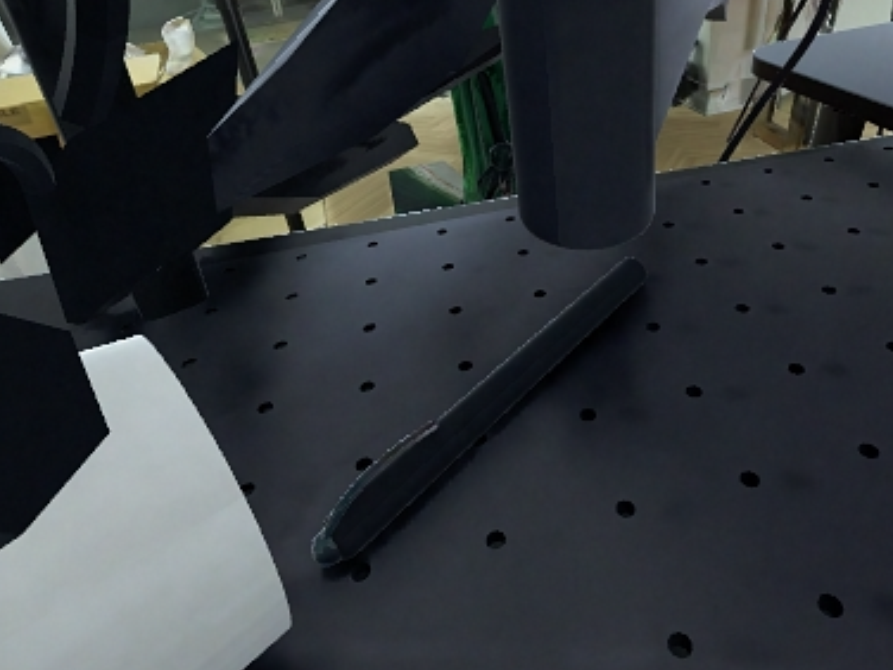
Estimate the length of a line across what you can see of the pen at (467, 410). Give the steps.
True span ≈ 12.8 cm
Opposite edges: (313, 557), (632, 256)
Span in the image = sqrt((632 - 313)^2 + (557 - 256)^2) = 439 px
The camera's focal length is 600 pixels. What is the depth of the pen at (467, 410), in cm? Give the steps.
Distance = focal length * true span / span in the image = 600 * 12.8 / 439 = 17.5 cm
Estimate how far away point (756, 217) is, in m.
0.245
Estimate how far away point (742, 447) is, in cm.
15.0
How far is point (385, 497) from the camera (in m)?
0.137
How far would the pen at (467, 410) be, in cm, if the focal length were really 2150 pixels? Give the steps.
Distance = focal length * true span / span in the image = 2150 * 12.8 / 439 = 62.7 cm
